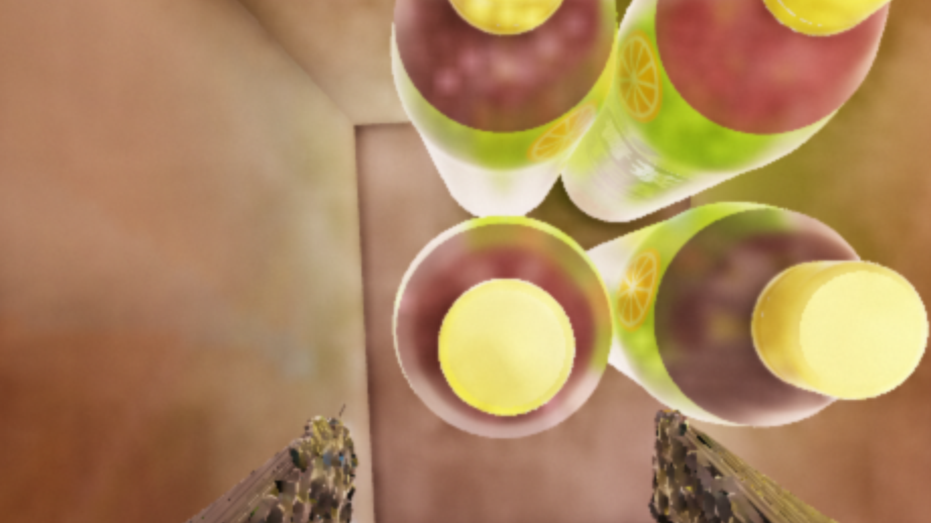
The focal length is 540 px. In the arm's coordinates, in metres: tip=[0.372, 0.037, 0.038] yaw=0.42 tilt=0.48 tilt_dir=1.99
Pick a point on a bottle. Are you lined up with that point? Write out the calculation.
Bottle: at (511, 150)
Spot straight below the gripper: (498, 413)
Gap right in the picture ≈ 0.006 m
Gap up in the picture ≈ 0.070 m
Picture right, in the arm's axes = (cos(yaw), sin(yaw)) = (cos(0.42), sin(0.42)) = (0.913, 0.408)
Picture up, in the arm's axes = (-sin(yaw), cos(yaw)) = (-0.408, 0.913)
Move = gap right · picture right + gap up · picture up = 0.006 · (0.913, 0.408) + 0.070 · (-0.408, 0.913) = (-0.023, 0.066) m
New position = tip + move = (0.372, 0.037) + (-0.023, 0.066) = (0.349, 0.103) m
Length of the move = √((-0.023)² + 0.066²) = 0.070 m
Lined up (within 0.02 m)? 0.070 ≥ 0.02, so no
